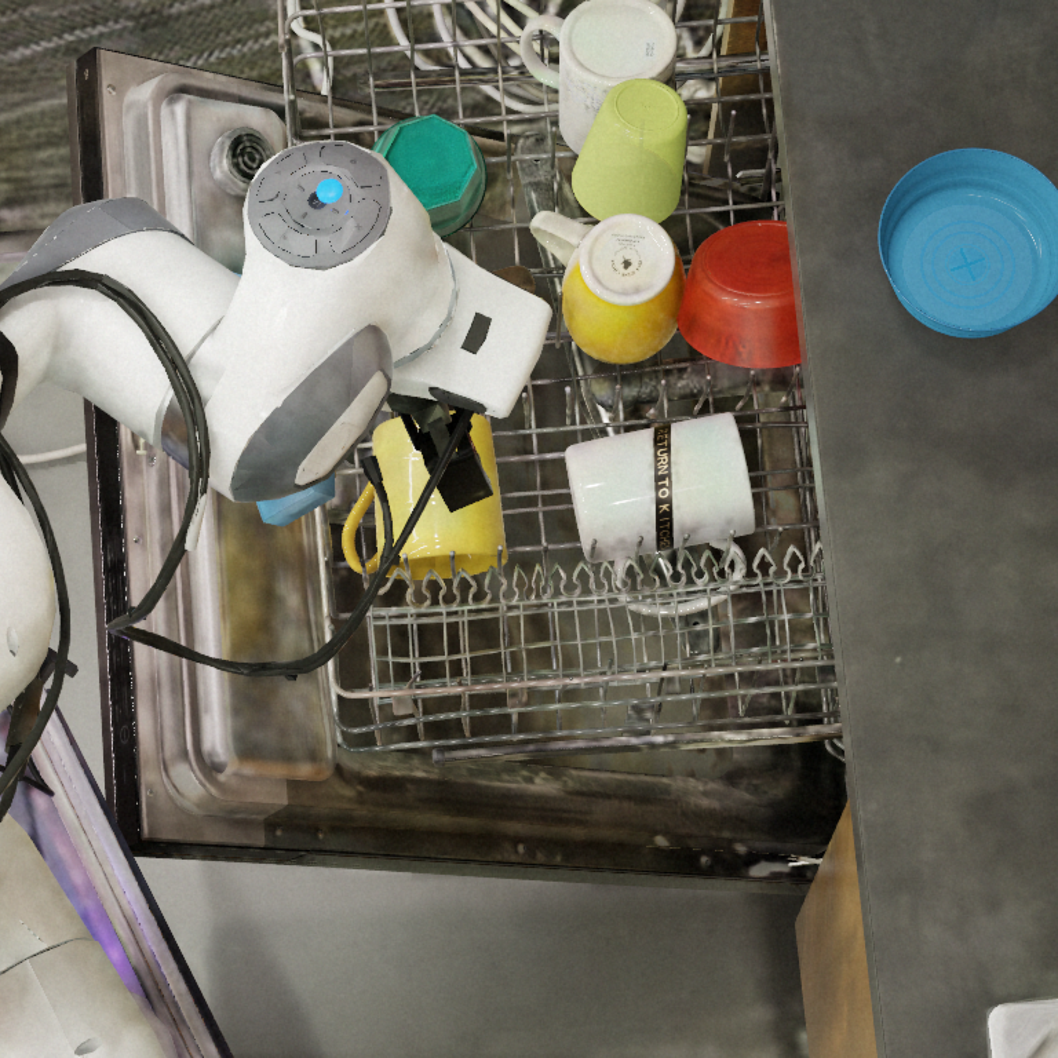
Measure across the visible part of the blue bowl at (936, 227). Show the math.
Real size: about 12.1 cm
Edges: (967, 148), (967, 337)
Size in pixels = 337 - 148 = 189 px
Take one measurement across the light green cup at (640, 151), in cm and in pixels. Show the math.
Real size: about 7.1 cm
Edges: (582, 146), (684, 155)
Size in pixels = sqrt((684 - 582)^2 + (155 - 146)^2) = 102 px
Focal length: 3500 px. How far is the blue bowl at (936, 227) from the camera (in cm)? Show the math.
Distance from the camera = focal length * real size / size in pixels = 3500 * 12.1 / 189 = 224.1 cm
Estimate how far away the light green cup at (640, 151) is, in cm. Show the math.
Distance from the camera = focal length * real size / size in pixels = 3500 * 7.1 / 102 = 243.6 cm
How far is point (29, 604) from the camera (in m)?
1.56
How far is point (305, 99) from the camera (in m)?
2.63
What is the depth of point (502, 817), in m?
2.55
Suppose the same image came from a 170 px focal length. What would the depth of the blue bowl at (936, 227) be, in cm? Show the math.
Distance from the camera = focal length * real size / size in pixels = 170 * 12.1 / 189 = 10.9 cm
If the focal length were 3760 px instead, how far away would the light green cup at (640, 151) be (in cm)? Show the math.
Distance from the camera = focal length * real size / size in pixels = 3760 * 7.1 / 102 = 261.7 cm
